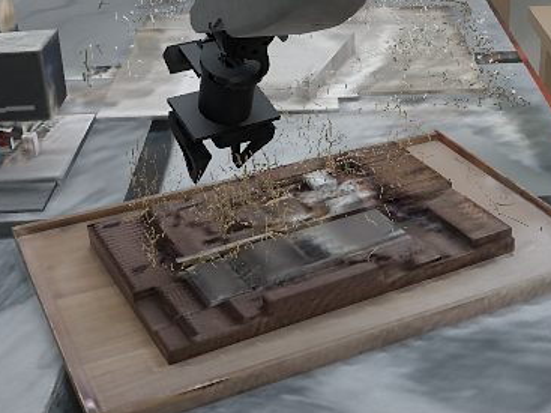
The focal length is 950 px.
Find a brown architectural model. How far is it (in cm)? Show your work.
Pixel: (286, 244)
Edge pixels: (117, 286), (445, 177)
Apparent span = √((445 − 117)² + (286 − 177)²) = 346 px
Real span ≈ 43.9 cm
Distance from the camera = focal length × real span ÷ apparent span = 950 × 43.9 ÷ 346 = 120.5 cm
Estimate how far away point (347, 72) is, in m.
1.719
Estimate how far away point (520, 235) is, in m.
1.190
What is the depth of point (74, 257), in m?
1.153
